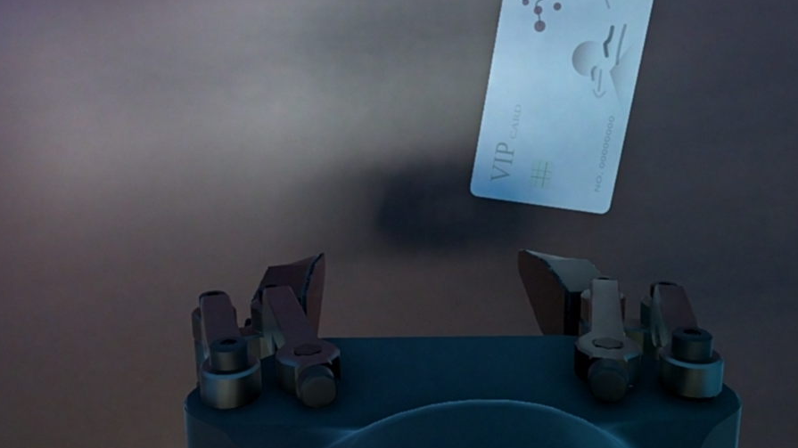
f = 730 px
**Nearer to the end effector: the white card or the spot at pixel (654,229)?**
white card

